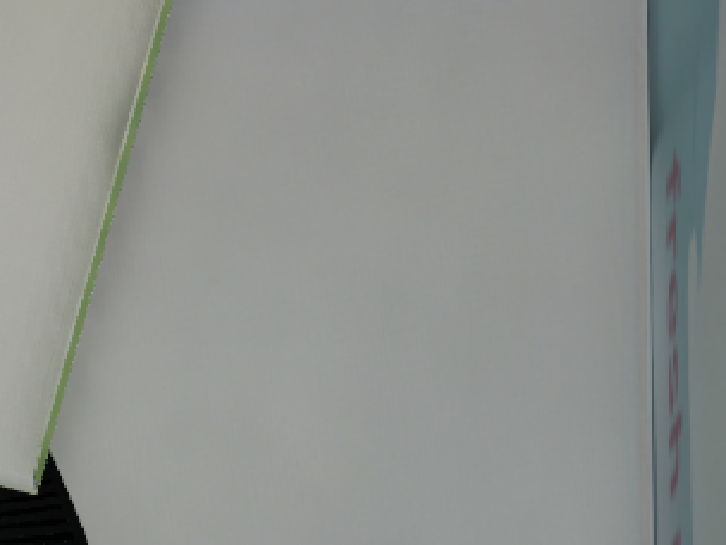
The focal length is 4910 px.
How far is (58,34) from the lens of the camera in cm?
95.9

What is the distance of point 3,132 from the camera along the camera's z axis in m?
0.954

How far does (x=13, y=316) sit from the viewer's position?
3.104 feet

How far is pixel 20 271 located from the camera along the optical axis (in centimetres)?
94.8

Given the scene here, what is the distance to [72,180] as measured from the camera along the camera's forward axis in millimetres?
953
